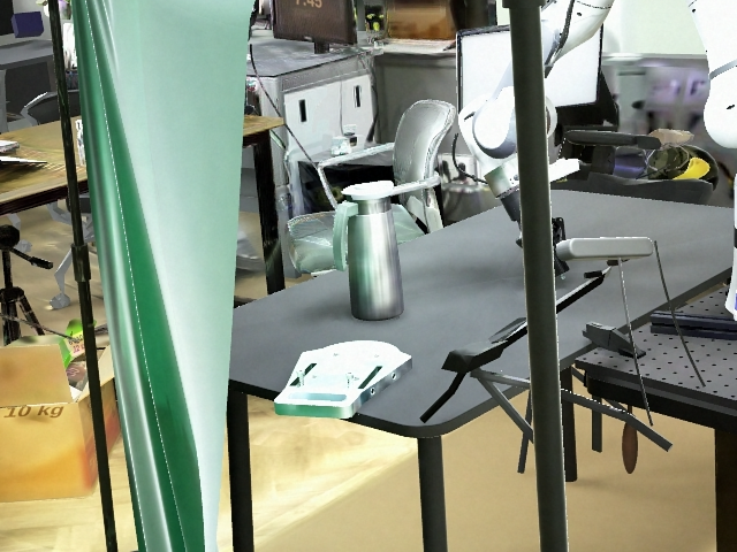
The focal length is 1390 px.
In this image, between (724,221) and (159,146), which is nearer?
(159,146)

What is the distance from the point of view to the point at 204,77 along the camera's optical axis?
1.609 metres

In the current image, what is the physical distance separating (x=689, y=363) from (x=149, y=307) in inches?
34.65

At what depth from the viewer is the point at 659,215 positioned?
3.011 meters

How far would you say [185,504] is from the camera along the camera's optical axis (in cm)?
228.4

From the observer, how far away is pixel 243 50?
4.698 feet

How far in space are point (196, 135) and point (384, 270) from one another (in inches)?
32.63

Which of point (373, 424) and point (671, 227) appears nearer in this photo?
point (373, 424)

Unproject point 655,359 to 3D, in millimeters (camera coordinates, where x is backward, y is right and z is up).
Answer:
(-2191, 452, -131)

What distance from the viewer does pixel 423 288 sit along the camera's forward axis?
104.15 inches

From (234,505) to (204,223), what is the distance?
0.996m

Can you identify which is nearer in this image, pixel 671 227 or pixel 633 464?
pixel 633 464

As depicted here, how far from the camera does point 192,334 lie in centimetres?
180.1

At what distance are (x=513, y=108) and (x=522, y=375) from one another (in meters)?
0.500

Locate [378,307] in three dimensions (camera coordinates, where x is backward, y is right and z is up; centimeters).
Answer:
(-246.4, 1.7, -5.6)

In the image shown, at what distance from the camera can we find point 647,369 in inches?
84.75

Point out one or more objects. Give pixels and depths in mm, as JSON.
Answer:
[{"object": "metal plate", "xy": [335, 401], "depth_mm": 2067}, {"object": "silver container", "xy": [377, 262], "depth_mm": 2443}, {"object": "white lid", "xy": [364, 194], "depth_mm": 2409}, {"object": "green curtain", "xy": [150, 73], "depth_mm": 1954}]

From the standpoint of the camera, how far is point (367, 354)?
2252 mm
